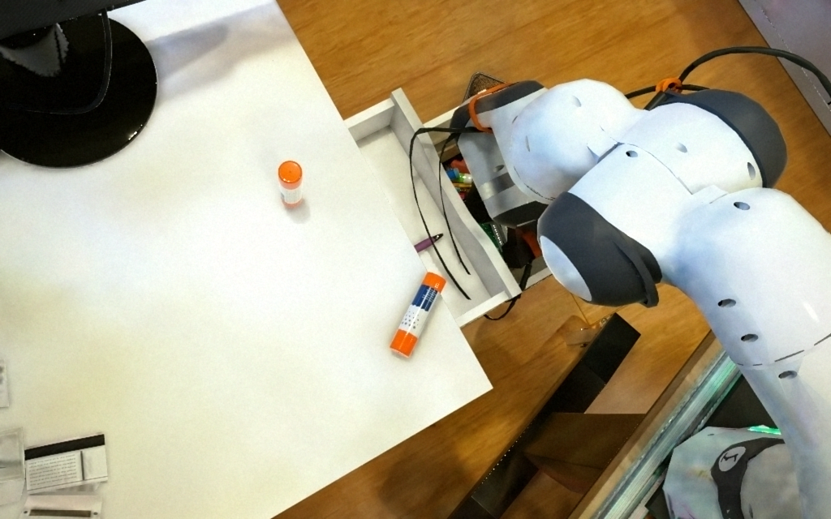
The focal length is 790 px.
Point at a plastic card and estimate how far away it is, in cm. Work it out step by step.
Pixel: (71, 453)
Edge pixels: (26, 470), (106, 455)
Apparent span = √((106 − 26)² + (470 − 455)²) = 81 px
Real span ≈ 8.5 cm
Distance = focal length × real span / apparent span = 790 × 8.5 / 81 = 82.9 cm
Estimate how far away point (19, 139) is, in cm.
92.4
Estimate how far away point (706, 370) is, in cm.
100.2
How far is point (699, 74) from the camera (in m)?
1.922
